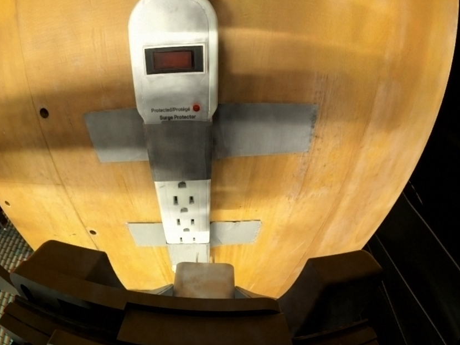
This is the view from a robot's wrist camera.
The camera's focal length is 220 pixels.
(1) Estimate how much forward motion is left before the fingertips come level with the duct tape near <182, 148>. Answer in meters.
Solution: 0.035 m
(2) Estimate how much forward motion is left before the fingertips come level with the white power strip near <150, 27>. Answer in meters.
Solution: 0.008 m
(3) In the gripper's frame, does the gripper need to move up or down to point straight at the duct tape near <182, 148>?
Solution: up
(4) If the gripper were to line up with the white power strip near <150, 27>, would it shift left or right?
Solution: left
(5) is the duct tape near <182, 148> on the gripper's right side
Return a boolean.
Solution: false
